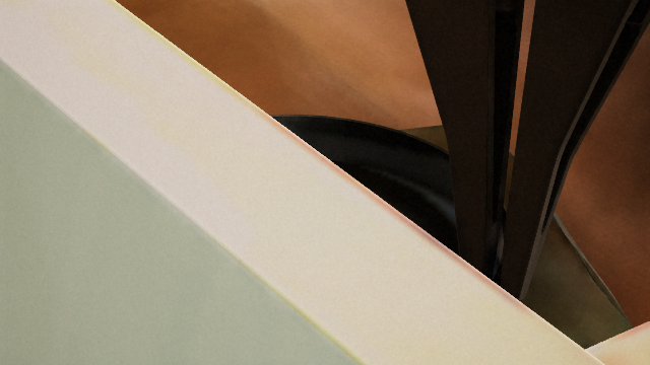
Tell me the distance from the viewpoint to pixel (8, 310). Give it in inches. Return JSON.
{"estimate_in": 12.1}
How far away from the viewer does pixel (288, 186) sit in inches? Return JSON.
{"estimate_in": 10.2}
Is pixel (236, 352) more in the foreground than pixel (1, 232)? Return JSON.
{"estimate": true}
